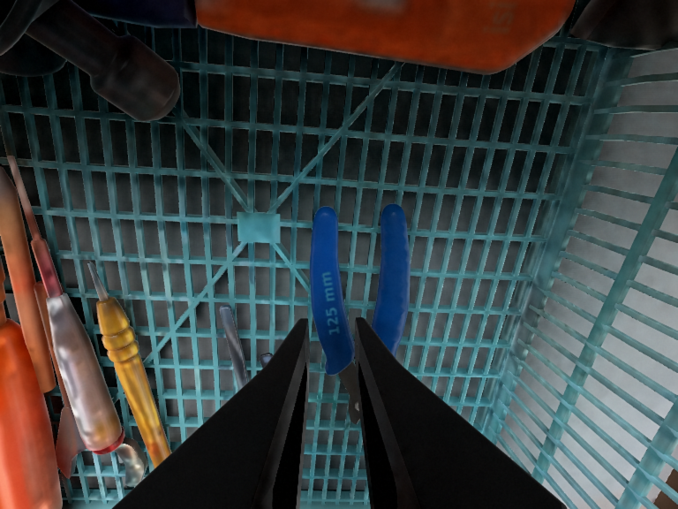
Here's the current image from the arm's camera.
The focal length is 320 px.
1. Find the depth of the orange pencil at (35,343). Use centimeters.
The orange pencil at (35,343) is at a depth of 14.0 centimeters.
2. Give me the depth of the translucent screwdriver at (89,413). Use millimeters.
The translucent screwdriver at (89,413) sits 146 millimeters from the camera.
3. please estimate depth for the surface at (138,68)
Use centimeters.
Along the camera's viewing axis, the surface at (138,68) is 9.4 centimeters out.
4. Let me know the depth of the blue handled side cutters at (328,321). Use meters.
The camera is separated from the blue handled side cutters at (328,321) by 0.141 meters.
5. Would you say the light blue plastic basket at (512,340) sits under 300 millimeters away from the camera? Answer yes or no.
yes
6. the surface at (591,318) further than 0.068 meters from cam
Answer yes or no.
yes
